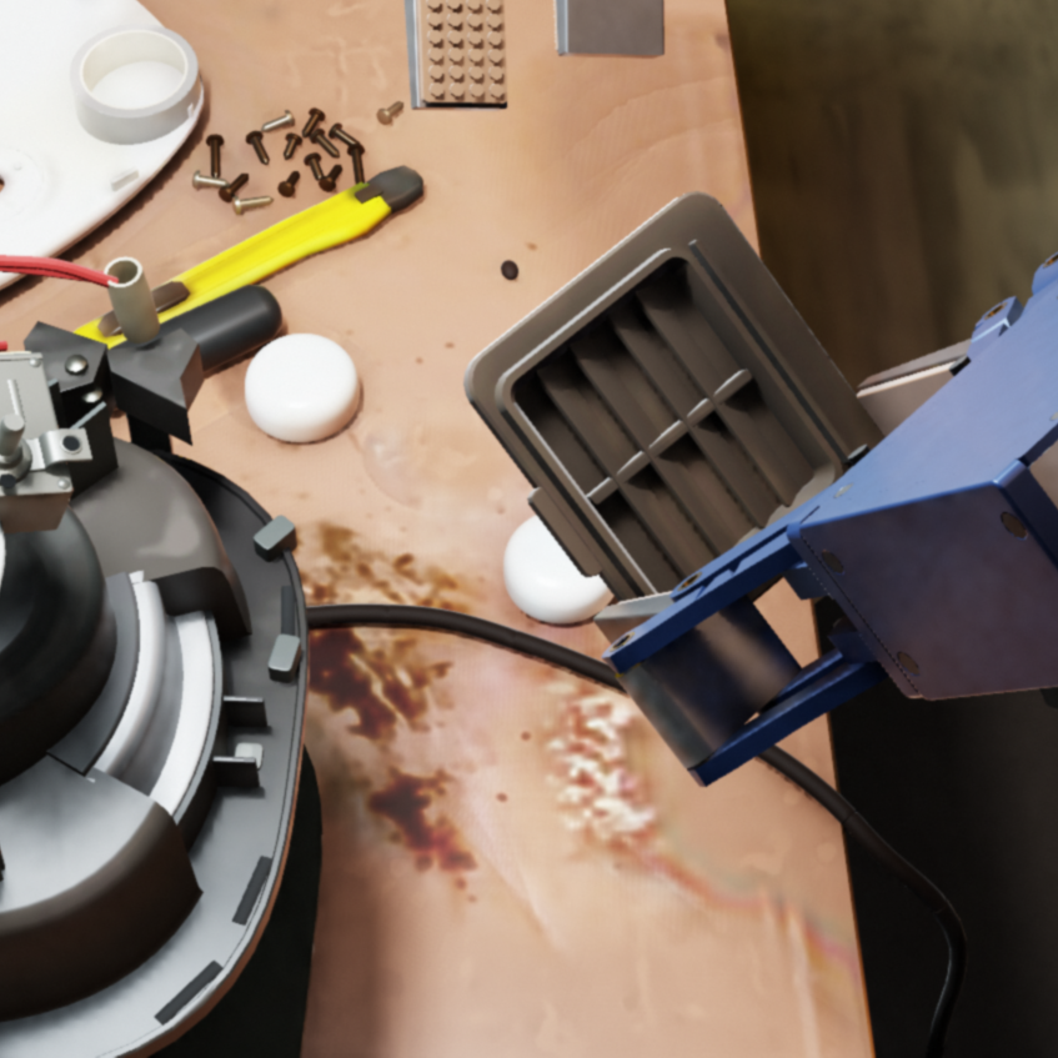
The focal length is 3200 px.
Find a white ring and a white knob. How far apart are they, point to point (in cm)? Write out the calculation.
White ring: pixel (139, 120), depth ≈ 114.1 cm
White knob: pixel (294, 401), depth ≈ 107.6 cm
Gap in the image plane ≈ 11.7 cm
Depth gap = 114.1 - 107.6 = 6.5 cm
Straight-line distance = √(gap in the image plane² + depth gap²) = √(11.7² + 6.5²) = 13.4 cm
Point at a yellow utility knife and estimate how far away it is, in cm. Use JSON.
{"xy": [210, 279], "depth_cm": 111.9}
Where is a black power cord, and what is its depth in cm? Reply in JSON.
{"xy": [949, 1003], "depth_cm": 104.4}
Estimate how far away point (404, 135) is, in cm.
117.5
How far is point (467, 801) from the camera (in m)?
1.003
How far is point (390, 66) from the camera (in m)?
1.196
